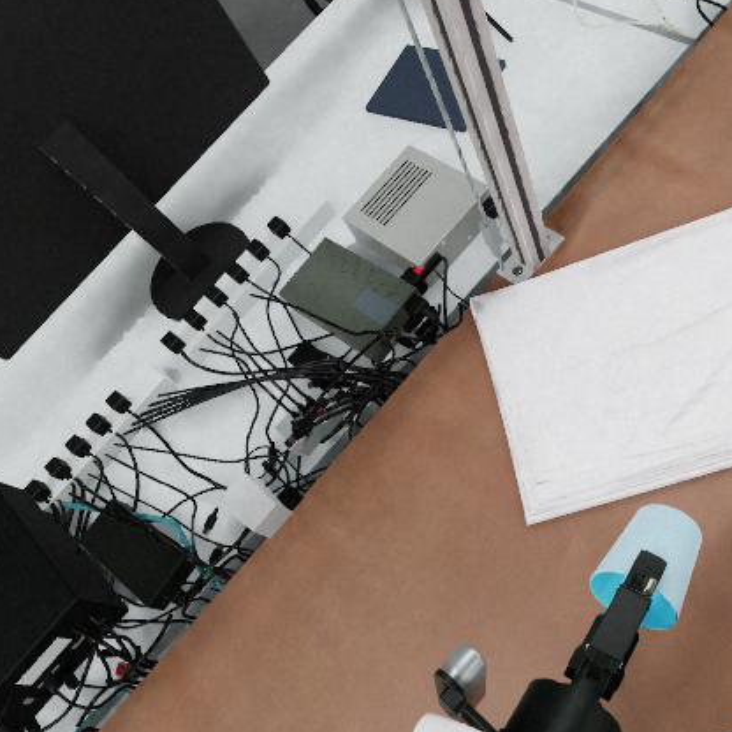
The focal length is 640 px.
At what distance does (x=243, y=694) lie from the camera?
0.809m

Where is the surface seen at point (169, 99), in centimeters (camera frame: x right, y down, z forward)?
(-25.3, -36.0, 109.8)

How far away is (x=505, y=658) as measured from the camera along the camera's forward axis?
0.680 meters

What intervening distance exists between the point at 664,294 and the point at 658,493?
271mm

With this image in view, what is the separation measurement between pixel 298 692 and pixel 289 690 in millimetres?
13

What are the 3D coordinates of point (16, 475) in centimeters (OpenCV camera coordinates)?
(-55.4, 20.9, 119.8)

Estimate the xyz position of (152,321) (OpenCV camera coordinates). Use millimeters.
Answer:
(-339, -51, 1241)

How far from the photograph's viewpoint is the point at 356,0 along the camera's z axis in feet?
4.721

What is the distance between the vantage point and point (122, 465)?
1.106 meters

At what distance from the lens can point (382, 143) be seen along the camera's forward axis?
1.209 metres

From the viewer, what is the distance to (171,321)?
4.001ft

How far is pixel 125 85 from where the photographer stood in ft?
3.466

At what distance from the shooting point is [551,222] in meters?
0.961

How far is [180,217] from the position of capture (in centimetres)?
134.5
